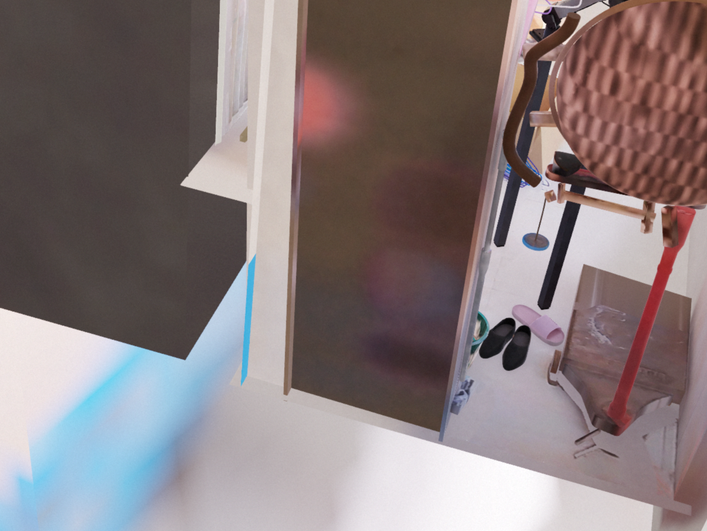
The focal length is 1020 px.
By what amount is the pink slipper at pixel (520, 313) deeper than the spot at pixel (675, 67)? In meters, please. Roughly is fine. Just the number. 1.6
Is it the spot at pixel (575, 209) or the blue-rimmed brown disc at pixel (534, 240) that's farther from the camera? spot at pixel (575, 209)
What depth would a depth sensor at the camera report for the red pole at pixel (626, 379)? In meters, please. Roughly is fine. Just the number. 3.8
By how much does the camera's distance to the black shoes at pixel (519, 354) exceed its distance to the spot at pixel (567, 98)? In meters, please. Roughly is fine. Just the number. 1.1
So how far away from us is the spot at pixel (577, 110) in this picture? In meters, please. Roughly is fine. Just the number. 3.0
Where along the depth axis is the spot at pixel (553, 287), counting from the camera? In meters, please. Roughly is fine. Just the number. 4.4
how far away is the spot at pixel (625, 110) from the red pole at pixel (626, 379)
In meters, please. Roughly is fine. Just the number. 1.2
